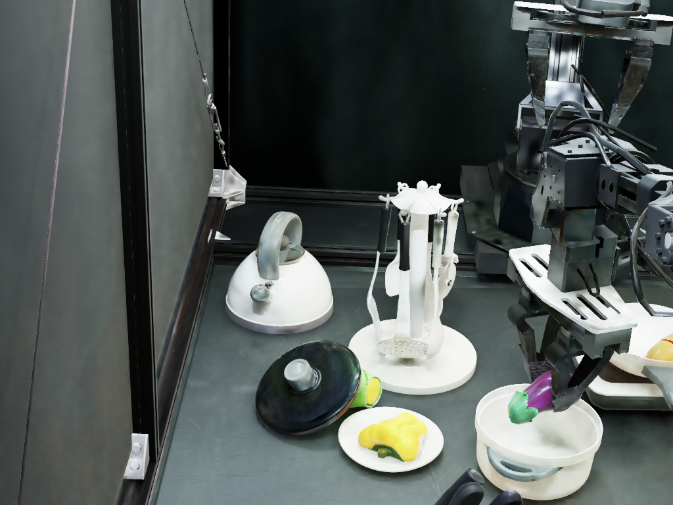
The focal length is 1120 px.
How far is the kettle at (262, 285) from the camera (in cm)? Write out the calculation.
Actual span ≈ 11.6 cm
Edges: (225, 303), (316, 260)
Apparent span = √((316 − 225)² + (303 − 260)²) = 101 px
Depth = focal length × actual span ÷ apparent span = 1120 × 11.6 ÷ 101 = 128.6 cm
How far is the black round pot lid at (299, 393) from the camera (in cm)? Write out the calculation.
Actual span ≈ 11.2 cm
Edges: (260, 419), (356, 356)
Apparent span = √((356 − 260)² + (419 − 356)²) = 115 px
Depth = focal length × actual span ÷ apparent span = 1120 × 11.2 ÷ 115 = 109.1 cm
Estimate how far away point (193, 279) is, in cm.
132.1
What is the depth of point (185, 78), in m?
1.231
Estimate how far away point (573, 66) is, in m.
1.363
